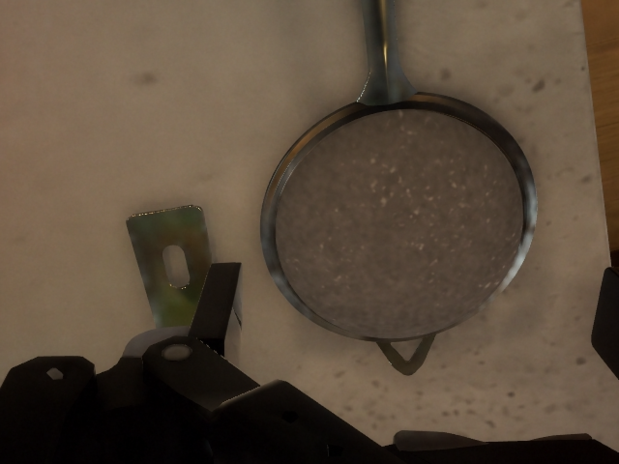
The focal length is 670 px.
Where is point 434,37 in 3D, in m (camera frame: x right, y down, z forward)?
(0.032, -0.050, 0.172)

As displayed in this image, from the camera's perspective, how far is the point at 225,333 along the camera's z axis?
12.6 cm

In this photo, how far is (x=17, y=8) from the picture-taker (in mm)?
169

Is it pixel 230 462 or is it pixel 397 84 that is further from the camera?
pixel 397 84

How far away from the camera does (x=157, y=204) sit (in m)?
0.188

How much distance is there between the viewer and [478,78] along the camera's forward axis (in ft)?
0.579

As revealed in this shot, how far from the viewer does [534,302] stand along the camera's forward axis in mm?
201

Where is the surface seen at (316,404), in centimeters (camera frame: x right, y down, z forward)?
(0.1, 2.4, 9.4)

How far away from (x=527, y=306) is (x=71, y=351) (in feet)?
0.458

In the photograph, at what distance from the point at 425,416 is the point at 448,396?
10mm

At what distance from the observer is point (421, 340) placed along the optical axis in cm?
20.6

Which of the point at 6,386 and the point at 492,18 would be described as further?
the point at 492,18

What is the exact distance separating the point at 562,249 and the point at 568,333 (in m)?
0.028

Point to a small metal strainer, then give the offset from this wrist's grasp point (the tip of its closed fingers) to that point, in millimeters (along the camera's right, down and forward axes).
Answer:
(414, 261), offset (0, -4, -1)

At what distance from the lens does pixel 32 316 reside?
20.1 centimetres

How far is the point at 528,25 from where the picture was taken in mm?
172

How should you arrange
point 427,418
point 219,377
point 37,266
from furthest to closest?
point 427,418
point 37,266
point 219,377

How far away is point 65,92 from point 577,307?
6.26 inches
